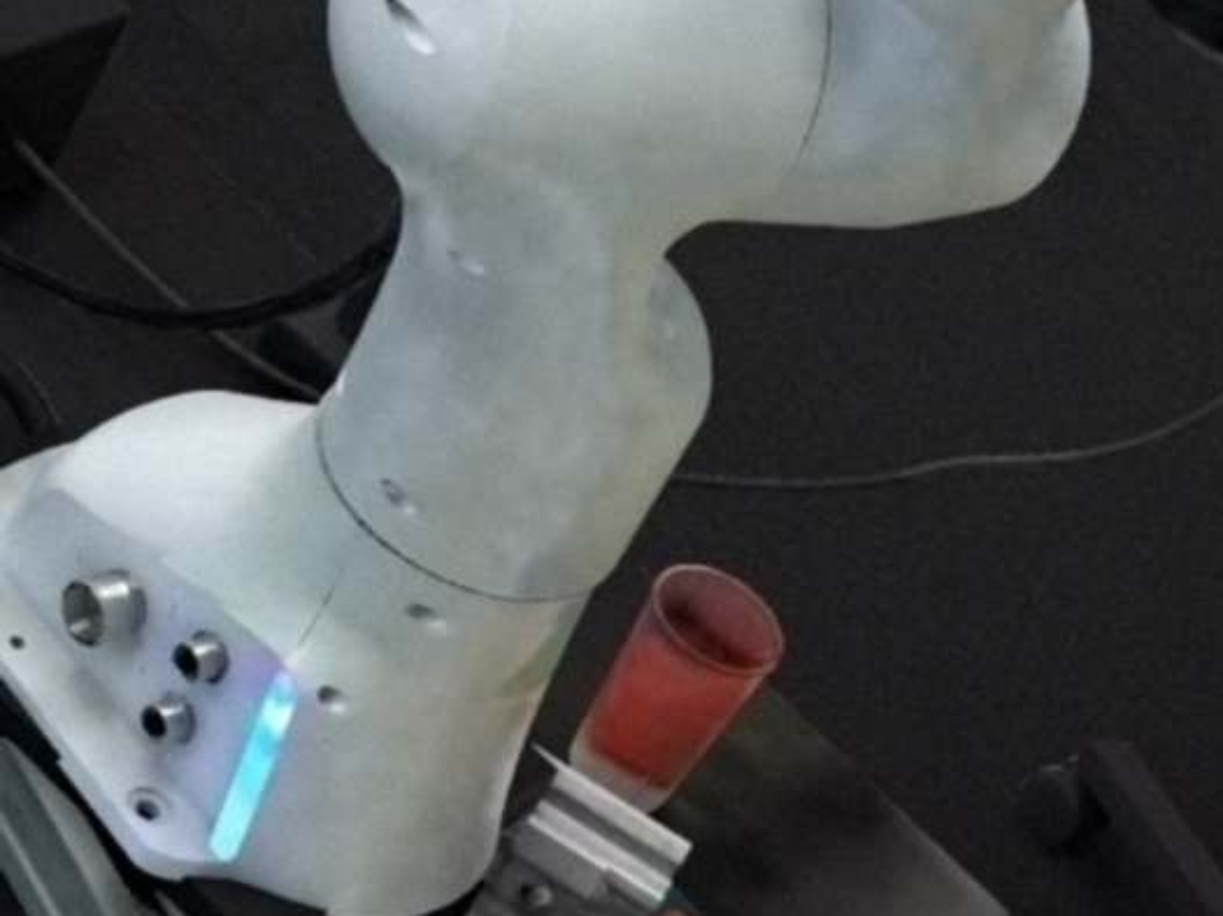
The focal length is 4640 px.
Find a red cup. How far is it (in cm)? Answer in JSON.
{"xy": [659, 677], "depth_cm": 172.8}
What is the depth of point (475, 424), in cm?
144.7
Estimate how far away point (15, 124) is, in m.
1.82
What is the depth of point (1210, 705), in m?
3.35
